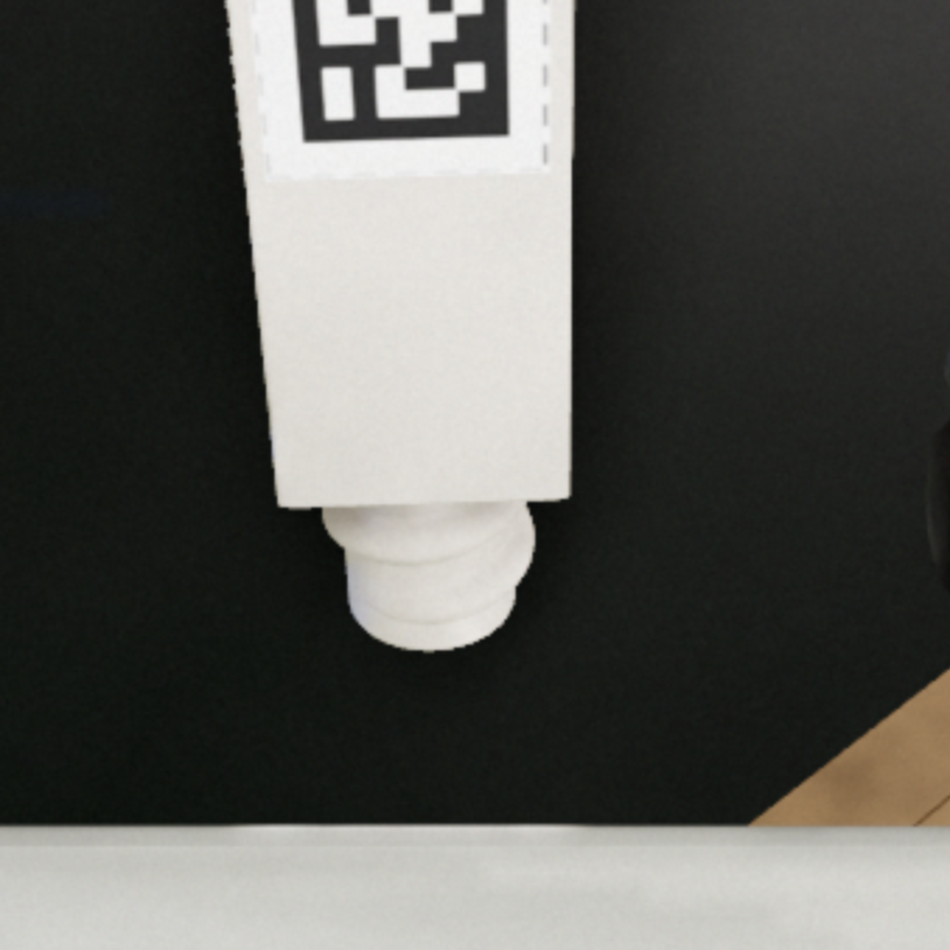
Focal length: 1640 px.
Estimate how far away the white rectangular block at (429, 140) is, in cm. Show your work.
Real span: about 3.2 cm
Edge pixels: (241, 140), (574, 140)
Span in pixels = 574 - 241 = 333 px
Distance = focal length * real span / span in pixels = 1640 * 3.2 / 333 = 15.8 cm
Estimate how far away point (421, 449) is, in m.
0.17
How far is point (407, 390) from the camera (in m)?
0.17
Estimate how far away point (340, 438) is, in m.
0.17
